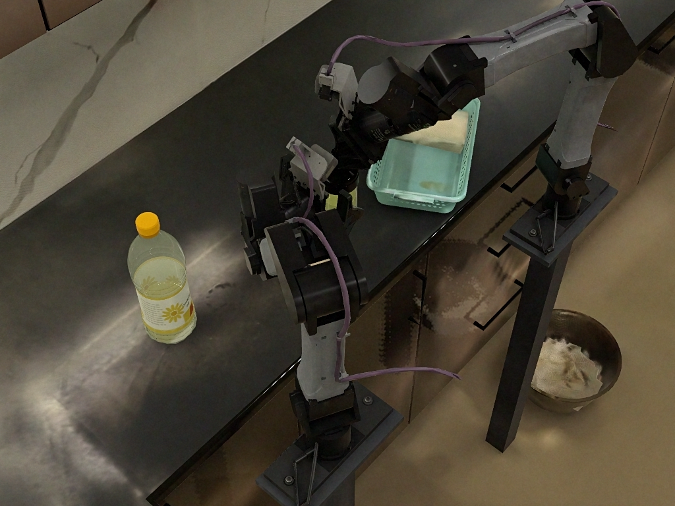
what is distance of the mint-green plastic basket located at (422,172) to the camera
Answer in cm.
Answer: around 182 cm
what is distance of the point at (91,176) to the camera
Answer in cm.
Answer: around 182 cm
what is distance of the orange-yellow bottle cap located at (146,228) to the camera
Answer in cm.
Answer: around 140 cm
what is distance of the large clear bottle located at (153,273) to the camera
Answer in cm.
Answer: around 144 cm
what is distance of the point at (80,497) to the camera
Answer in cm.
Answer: around 143 cm
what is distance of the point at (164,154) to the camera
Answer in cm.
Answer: around 186 cm
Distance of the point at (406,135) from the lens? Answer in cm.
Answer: around 186 cm
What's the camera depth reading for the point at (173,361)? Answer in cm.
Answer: around 157 cm
